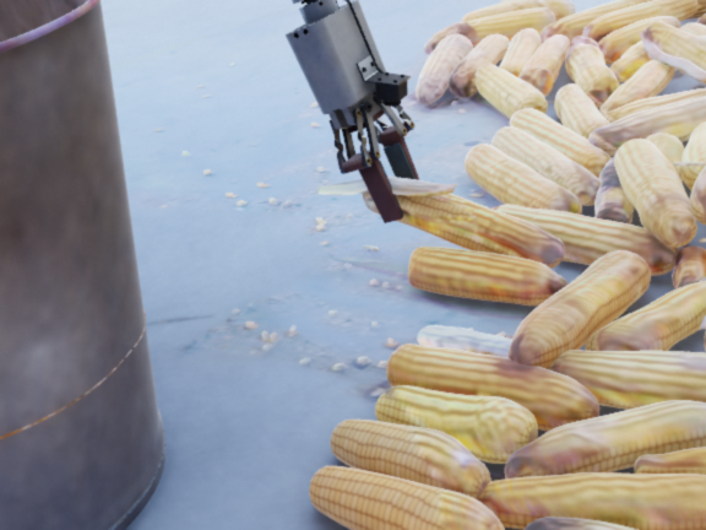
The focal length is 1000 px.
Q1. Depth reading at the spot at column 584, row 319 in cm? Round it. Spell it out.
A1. eighty centimetres

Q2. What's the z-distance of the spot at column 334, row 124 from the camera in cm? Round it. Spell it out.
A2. ninety-four centimetres

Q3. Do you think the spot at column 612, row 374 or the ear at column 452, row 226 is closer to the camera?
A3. the spot at column 612, row 374

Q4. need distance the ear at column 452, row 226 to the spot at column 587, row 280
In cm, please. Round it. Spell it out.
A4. sixteen centimetres

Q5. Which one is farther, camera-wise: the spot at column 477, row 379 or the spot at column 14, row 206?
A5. the spot at column 477, row 379

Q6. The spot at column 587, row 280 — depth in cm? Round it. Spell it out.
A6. eighty-four centimetres

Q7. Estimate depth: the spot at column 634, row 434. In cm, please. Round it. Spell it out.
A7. sixty-nine centimetres

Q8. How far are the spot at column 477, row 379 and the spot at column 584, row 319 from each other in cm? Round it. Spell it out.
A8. eleven centimetres

